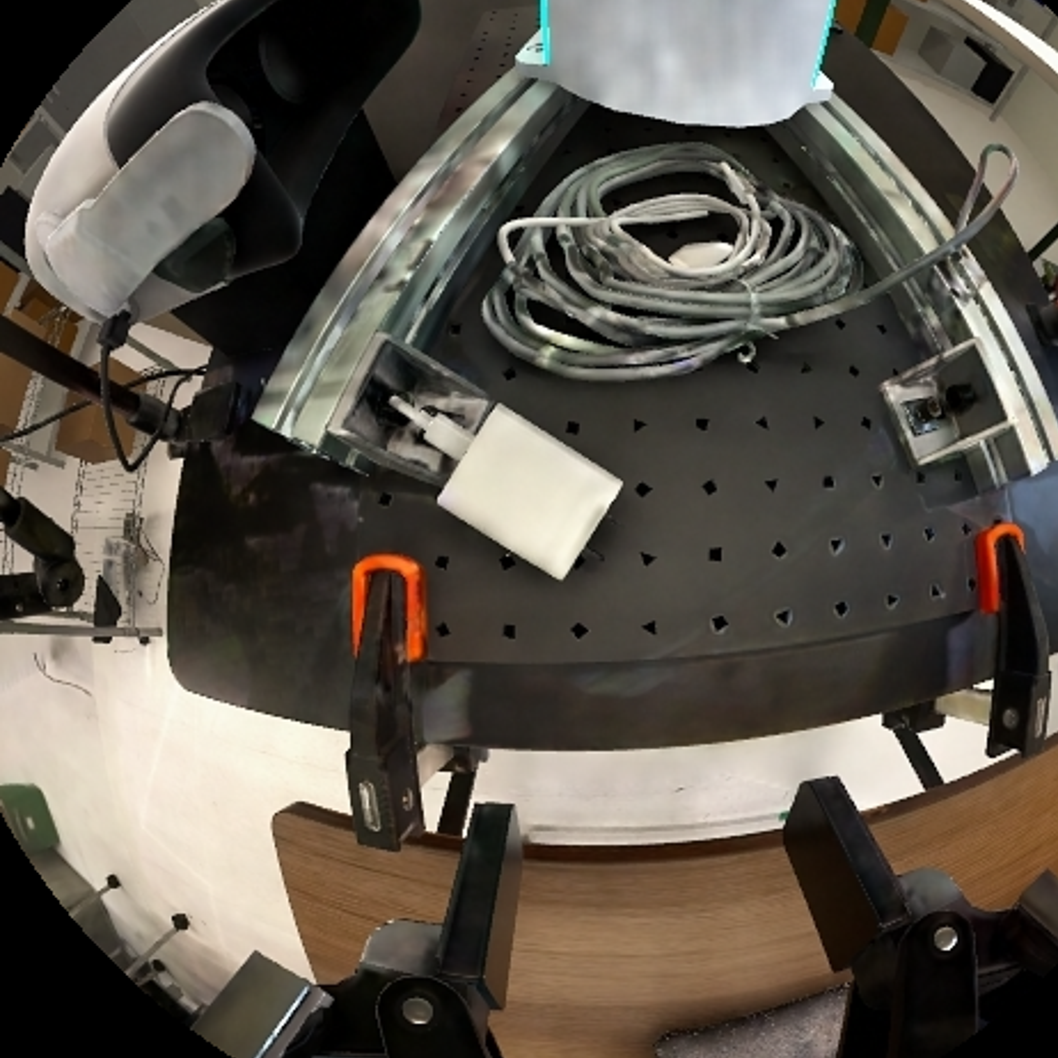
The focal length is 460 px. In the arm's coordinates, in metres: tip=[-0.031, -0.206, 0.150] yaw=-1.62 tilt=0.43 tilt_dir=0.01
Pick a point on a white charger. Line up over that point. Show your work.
White charger: at (539, 504)
Where the gripper would land: (630, 710)
Error right in the image: about -0.030 m
Error up in the image: about 0.073 m
Image right, in the arm's axes = (cos(yaw), sin(yaw)) = (cos(-1.62), sin(-1.62)) = (-0.049, -0.999)
Image up, in the arm's axes = (-sin(yaw), cos(yaw)) = (0.999, -0.049)
Move = error right * image right + error up * image up = -0.030 * (-0.049, -0.999) + 0.073 * (0.999, -0.049) = (0.074, 0.026) m
New position = tip + move = (-0.031, -0.206) + (0.074, 0.026) = (0.043, -0.180) m
Distance to move = sqrt(0.074^2 + 0.026^2) = 0.078 m
Lined up before moving (within 0.02 m)? 0.078 >= 0.02, so no
